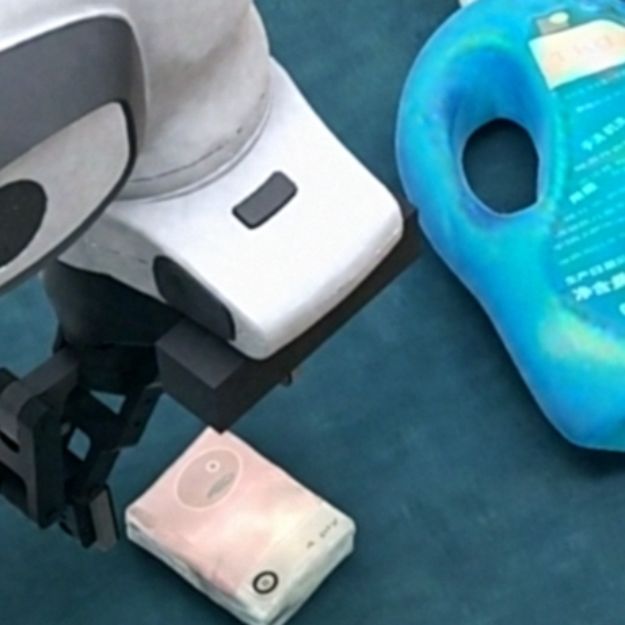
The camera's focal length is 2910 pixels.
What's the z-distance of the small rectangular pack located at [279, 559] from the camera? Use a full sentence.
In camera coordinates, the small rectangular pack located at [279, 559] has a depth of 112.2 cm.
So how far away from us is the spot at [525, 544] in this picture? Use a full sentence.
The spot at [525, 544] sits 114.9 cm from the camera.
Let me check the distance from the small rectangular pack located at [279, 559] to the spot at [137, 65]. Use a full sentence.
The small rectangular pack located at [279, 559] and the spot at [137, 65] sit about 36.6 cm from each other.
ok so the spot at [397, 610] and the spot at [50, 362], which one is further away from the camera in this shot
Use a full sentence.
Comparing the spot at [397, 610] with the spot at [50, 362], the object at greater depth is the spot at [397, 610].
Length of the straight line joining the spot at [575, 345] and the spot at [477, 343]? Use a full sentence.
The spot at [575, 345] and the spot at [477, 343] are 8.1 cm apart.
